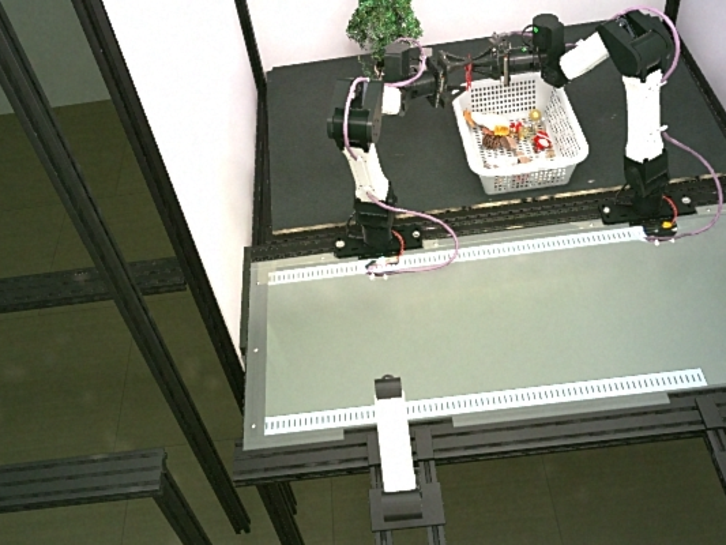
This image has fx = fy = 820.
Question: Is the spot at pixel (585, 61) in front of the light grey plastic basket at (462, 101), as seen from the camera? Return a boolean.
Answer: true

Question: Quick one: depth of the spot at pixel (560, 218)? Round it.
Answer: 1.9m

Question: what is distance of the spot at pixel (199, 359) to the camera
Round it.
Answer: 2.7m

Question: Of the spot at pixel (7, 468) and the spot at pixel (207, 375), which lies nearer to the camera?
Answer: the spot at pixel (7, 468)

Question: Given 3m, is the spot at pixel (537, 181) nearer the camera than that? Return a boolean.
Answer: true

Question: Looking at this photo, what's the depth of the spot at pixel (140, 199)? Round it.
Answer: 3.3m

